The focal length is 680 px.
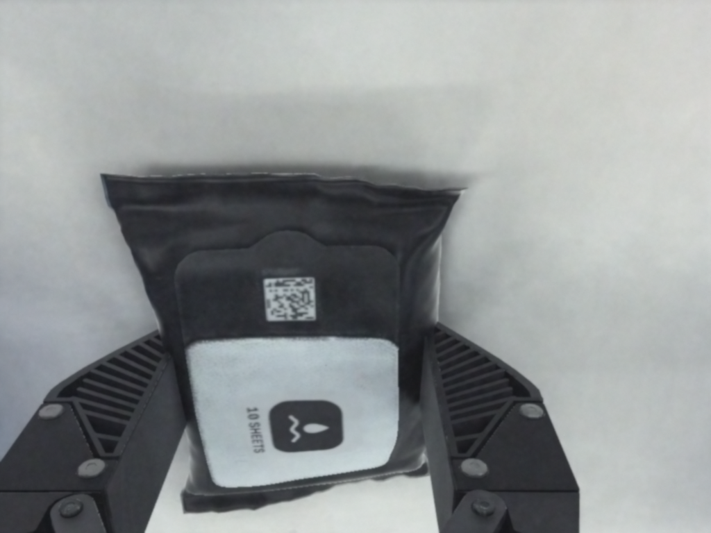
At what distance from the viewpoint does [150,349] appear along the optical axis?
17.7 centimetres

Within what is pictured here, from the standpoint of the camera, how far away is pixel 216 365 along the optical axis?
174mm

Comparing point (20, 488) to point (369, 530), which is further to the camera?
point (369, 530)

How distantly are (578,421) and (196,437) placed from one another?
0.12 metres

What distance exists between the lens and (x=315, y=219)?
0.16 metres

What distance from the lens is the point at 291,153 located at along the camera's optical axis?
171 mm

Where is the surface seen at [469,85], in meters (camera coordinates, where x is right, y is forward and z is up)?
(0.027, 0.161, 0.043)

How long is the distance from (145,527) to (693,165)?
0.16 meters

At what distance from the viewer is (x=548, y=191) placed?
0.18 meters

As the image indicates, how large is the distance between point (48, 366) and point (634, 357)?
0.18 metres

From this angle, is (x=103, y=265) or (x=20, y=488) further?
(x=103, y=265)

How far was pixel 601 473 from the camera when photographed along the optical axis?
0.24 metres

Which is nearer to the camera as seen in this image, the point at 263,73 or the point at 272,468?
the point at 263,73

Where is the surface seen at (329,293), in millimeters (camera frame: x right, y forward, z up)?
(-6, 166, -7)

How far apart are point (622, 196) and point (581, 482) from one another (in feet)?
0.38

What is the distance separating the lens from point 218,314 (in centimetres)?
16.7

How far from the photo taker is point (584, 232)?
0.18 metres
